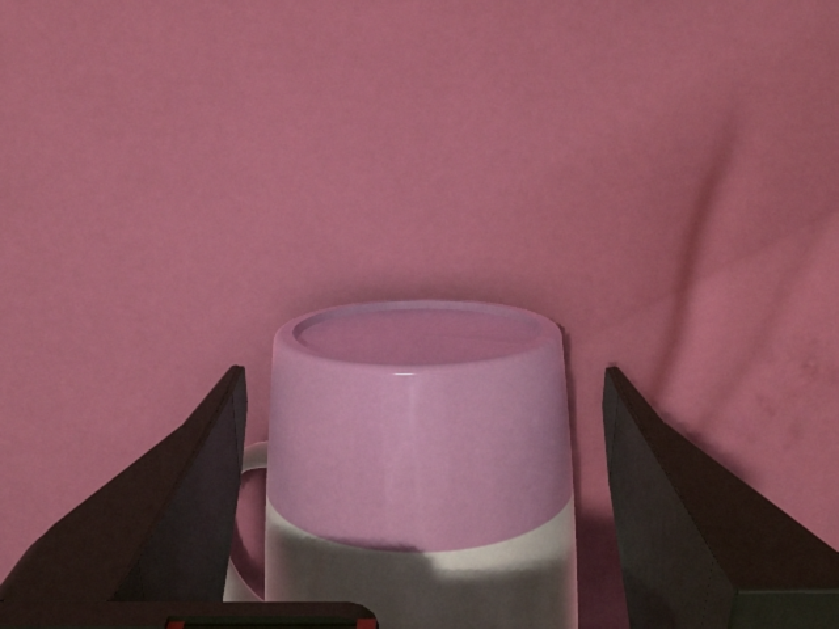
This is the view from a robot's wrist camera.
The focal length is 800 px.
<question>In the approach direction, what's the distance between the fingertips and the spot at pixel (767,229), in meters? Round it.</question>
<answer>In the pointing direction, the distance still to close between the jaws and the spot at pixel (767,229) is 0.04 m.</answer>
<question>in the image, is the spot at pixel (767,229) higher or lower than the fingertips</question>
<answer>The spot at pixel (767,229) is higher in the image.</answer>
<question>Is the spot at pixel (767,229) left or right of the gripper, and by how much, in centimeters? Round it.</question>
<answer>Measured left/right from the fingertips, the spot at pixel (767,229) sits 9 cm to the right.</answer>
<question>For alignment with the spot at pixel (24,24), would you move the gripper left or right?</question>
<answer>For alignment with the spot at pixel (24,24), the direction of travel is left.</answer>
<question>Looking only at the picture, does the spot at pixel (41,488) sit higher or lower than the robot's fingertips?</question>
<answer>In the picture, the spot at pixel (41,488) appears lower than the robot's fingertips.</answer>
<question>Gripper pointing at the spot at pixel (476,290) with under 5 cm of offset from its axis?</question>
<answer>Yep.</answer>
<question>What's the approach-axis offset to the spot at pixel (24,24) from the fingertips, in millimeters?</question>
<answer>The along-axis distance from the fingertips to the spot at pixel (24,24) works out to 44 mm.</answer>
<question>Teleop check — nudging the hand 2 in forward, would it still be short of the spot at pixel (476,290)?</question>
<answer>Nope.</answer>
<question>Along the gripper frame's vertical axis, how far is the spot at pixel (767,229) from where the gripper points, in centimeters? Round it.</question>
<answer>The up/down offset of the spot at pixel (767,229) from the tool axis, in the gripper's frame, is 4 cm up.</answer>
